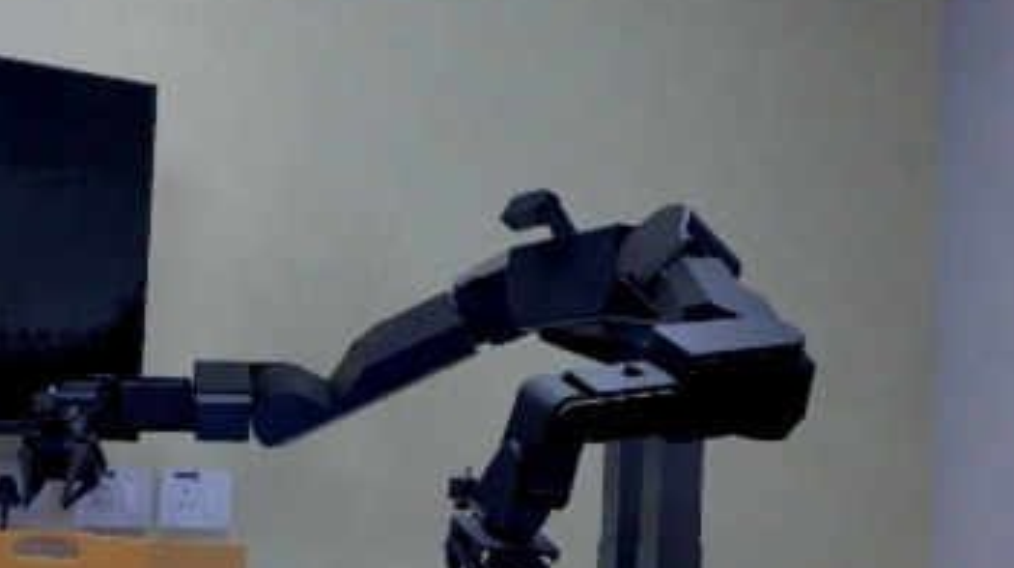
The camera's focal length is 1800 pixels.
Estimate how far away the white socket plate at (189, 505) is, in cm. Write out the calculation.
Physical size ≈ 11.1 cm
Edges: (160, 499), (231, 499)
Apparent size = 231 − 160 = 71 px
Depth = focal length × physical size ÷ apparent size = 1800 × 11.1 ÷ 71 = 281.4 cm
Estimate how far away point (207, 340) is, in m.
2.796
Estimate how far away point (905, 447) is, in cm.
359.3
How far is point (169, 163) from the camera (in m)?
2.769
